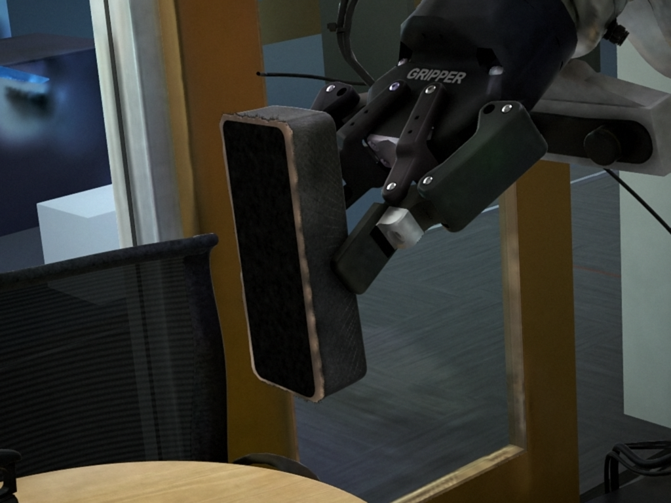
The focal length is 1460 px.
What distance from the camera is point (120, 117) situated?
2261mm

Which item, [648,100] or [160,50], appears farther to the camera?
[160,50]

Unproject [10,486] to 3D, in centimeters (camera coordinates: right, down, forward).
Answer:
(-28.0, 20.3, 125.8)

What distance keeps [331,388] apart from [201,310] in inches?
58.93

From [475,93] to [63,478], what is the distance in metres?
1.308

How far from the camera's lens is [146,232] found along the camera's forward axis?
2290mm

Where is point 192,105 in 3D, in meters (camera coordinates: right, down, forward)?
(-0.214, -0.219, 2.193)

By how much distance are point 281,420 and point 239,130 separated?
181.9 cm

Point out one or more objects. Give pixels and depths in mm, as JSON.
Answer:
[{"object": "black whiteboard eraser", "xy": [287, 184], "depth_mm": 616}]

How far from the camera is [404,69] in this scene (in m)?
0.710

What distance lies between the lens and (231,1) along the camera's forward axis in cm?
220.8

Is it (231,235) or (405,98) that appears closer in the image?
(405,98)

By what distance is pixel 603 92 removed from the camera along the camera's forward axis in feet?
2.374

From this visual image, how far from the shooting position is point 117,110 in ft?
7.423

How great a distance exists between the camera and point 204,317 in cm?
212.7

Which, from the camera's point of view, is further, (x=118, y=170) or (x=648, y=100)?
(x=118, y=170)

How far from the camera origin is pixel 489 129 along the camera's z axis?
634mm

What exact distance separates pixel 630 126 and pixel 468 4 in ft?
0.350
